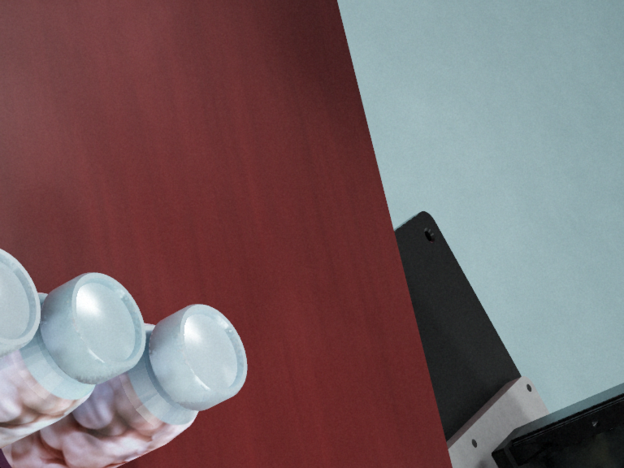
[INFO] distant one of pixel (342, 284), pixel (544, 448): Pixel (544, 448)
[INFO] pixel (270, 100) distance to camera: 80.8 centimeters
[INFO] pixel (236, 290) depth: 73.8 centimeters
[INFO] pixel (41, 452) range from camera: 59.3 centimeters
